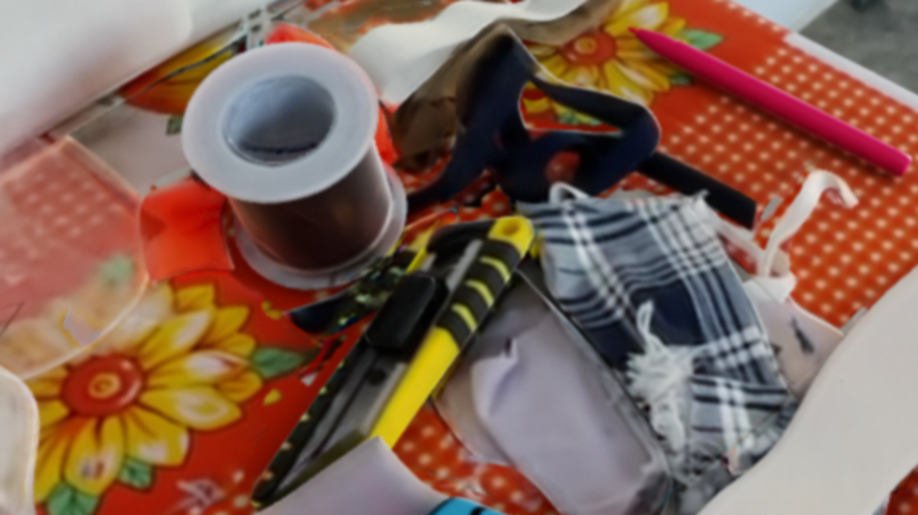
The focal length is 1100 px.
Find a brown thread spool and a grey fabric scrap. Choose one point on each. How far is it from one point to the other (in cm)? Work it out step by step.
Brown thread spool: at (313, 158), depth ≈ 32.9 cm
Grey fabric scrap: at (514, 395), depth ≈ 34.5 cm
Gap across the image ≈ 9.3 cm
Depth gap = 34.5 - 32.9 = 1.6 cm
Total distance = sqrt(gap across the image^2 + depth gap^2) = sqrt(9.3^2 + 1.6^2) = 9.4 cm
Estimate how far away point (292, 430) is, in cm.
32.8
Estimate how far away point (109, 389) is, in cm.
34.5
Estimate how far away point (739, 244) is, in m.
0.386
